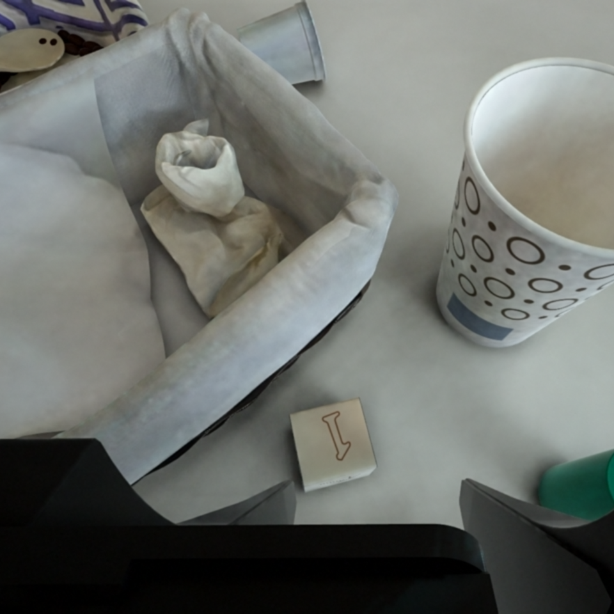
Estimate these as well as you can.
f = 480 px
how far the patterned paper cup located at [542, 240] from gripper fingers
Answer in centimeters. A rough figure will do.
Around 10 centimeters to the patterned paper cup located at [542, 240].
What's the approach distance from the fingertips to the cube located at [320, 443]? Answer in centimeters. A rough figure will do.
3 centimeters in the pointing direction.
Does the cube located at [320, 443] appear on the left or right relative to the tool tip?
Left, as far as I can tell.
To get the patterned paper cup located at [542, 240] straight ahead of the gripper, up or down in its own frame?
To aim directly at the patterned paper cup located at [542, 240], the end effector must shift, in its own frame, up.
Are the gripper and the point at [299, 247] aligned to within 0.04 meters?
no
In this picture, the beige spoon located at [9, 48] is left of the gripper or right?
The beige spoon located at [9, 48]? left.
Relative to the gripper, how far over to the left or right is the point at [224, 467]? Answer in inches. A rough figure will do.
Maybe 3 inches to the left.
